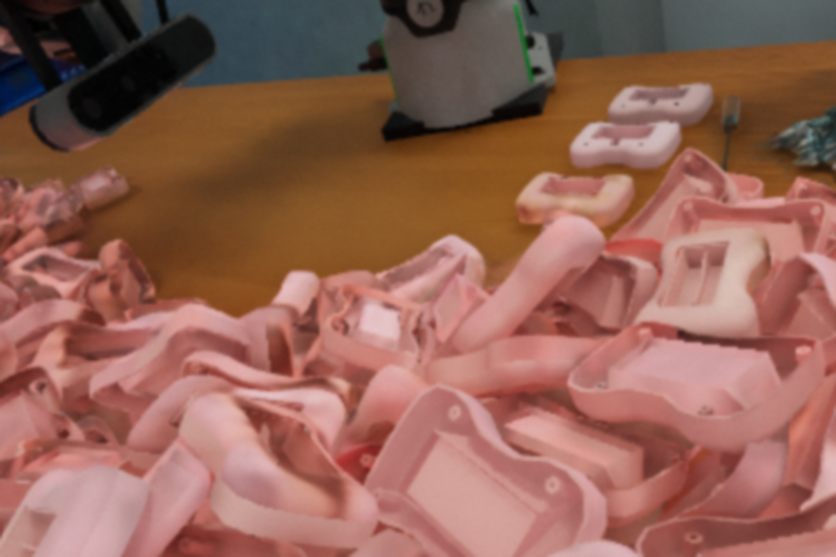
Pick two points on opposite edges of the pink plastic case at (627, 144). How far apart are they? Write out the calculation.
True size ≈ 8.6 cm
Edges: (572, 144), (679, 144)
Size in the image = 679 - 572 = 107 px
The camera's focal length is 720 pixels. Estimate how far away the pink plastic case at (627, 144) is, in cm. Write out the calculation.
Distance = focal length × true size / size in the image = 720 × 8.6 / 107 = 57.9 cm
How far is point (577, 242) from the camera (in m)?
0.318
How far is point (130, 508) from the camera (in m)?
0.207
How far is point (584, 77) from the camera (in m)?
0.758
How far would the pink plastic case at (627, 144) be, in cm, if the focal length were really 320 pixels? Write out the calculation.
Distance = focal length × true size / size in the image = 320 × 8.6 / 107 = 25.7 cm
